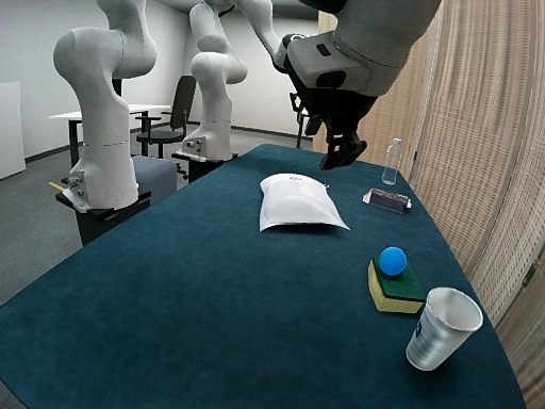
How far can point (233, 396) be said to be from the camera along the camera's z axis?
0.718 feet

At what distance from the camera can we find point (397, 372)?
10.01 inches

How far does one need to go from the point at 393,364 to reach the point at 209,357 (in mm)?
218

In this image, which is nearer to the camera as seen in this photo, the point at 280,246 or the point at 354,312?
the point at 354,312

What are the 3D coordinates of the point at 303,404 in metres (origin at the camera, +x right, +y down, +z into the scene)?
(0.031, 0.200, 0.218)

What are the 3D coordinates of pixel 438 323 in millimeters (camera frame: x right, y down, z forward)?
(174, 124, 228)

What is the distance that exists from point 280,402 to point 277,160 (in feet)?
3.127

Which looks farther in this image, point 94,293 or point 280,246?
point 280,246

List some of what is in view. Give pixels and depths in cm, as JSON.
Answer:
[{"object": "blue ball", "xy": [396, 261], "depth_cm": 37.3}, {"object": "clear bottle", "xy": [394, 162], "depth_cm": 95.1}, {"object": "translucent white bag", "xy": [296, 192], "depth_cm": 57.8}, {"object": "silvery-white cup", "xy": [444, 312], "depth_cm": 27.9}]

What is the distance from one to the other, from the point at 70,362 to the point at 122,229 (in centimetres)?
30.4

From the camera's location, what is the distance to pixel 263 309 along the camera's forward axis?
34.3cm

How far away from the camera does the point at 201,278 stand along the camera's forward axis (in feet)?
1.259

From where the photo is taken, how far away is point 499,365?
0.779 ft

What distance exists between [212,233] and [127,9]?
19.20 inches

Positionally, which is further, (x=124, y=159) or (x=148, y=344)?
(x=124, y=159)

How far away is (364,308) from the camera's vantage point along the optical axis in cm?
36.0

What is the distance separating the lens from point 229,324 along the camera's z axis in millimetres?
310

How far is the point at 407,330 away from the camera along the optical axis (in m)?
0.318
